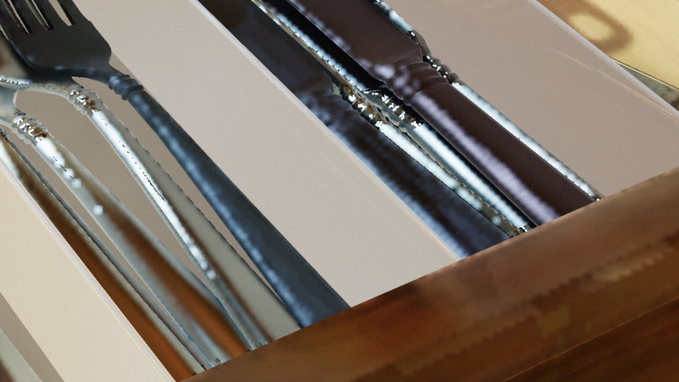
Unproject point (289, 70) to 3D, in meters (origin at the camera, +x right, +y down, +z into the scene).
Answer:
(-0.014, -0.033, 0.437)

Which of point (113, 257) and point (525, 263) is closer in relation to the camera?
point (525, 263)

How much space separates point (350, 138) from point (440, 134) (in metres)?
0.027

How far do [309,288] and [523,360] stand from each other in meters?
0.146

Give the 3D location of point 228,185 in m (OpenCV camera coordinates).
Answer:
(-0.028, -0.001, 0.410)

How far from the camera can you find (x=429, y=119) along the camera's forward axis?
1.388 feet

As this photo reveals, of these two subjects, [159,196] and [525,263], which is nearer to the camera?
[525,263]

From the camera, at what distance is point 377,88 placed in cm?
44.1

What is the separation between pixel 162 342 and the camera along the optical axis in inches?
14.53

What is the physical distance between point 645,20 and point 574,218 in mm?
250

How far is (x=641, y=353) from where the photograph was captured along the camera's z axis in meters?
0.264

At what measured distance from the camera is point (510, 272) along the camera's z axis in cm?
25.3

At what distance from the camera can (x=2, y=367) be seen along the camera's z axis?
364 millimetres

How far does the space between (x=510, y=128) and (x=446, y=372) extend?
0.633ft

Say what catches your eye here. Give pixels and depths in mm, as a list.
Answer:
- fork [211,326]: 379 mm
- table knife [540,184]: 400 mm

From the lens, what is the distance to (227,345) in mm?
375

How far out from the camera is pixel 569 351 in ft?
0.839
